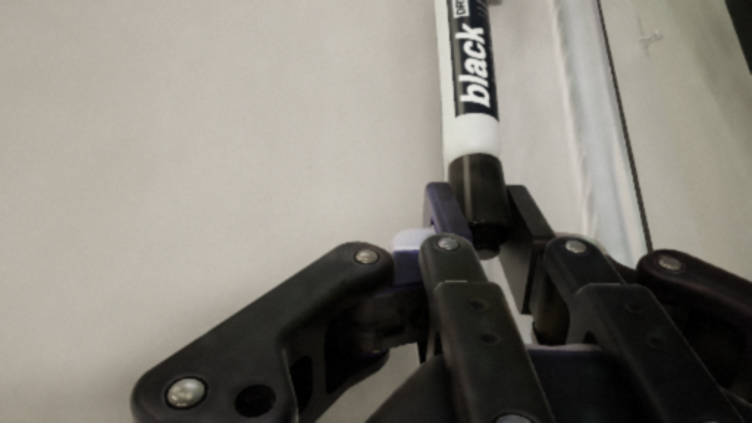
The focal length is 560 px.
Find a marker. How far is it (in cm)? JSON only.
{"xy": [466, 62], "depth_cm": 17.2}
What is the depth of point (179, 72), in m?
0.145
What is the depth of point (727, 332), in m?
0.115
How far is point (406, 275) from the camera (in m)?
0.120
